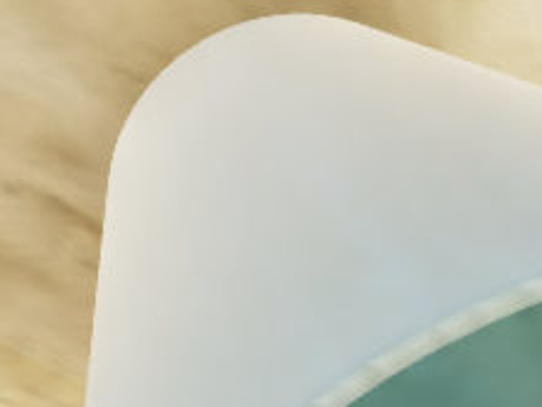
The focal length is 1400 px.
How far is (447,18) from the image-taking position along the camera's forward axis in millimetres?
240

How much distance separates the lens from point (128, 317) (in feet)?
0.420

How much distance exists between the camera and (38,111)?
229mm

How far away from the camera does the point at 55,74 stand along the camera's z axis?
228 mm

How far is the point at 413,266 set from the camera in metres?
0.091

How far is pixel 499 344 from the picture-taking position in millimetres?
202

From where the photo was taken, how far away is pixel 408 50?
0.164 metres

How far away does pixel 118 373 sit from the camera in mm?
120

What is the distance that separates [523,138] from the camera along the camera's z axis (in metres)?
0.111
